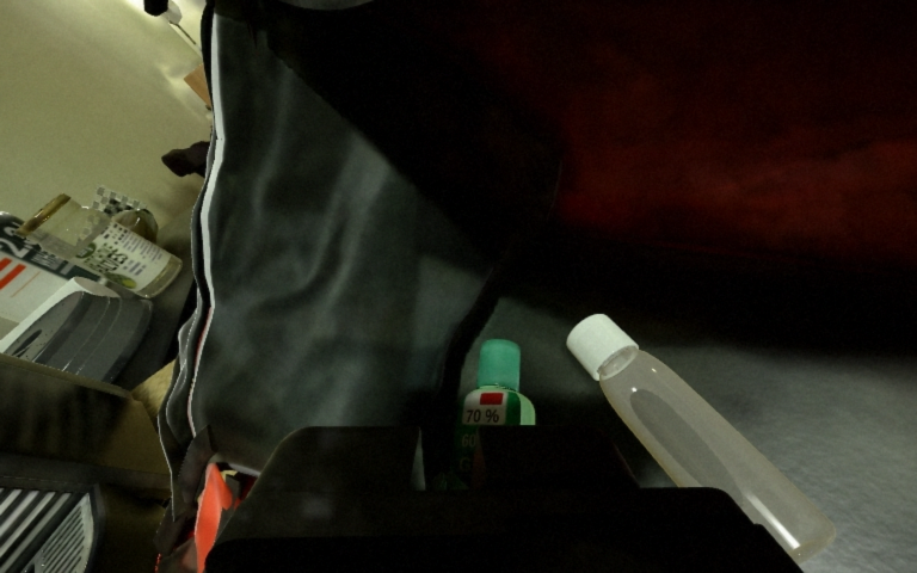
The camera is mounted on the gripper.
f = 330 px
Compared with the jaws, the spot at (299, 346) is off to the left.
Compared with the jaws, the spot at (111, 442) is off to the left.
Compared with the jaws, the spot at (334, 102) is off to the left.
In the wrist view, the vertical jog that puts the tool tip in line with the spot at (299, 346) is 0.06 m up.
From the wrist cam's viewpoint, getting the tool on the spot at (334, 102) means going up.
Depth-wise, along the approach, the spot at (334, 102) lies in front of the fingers by 0.05 m.
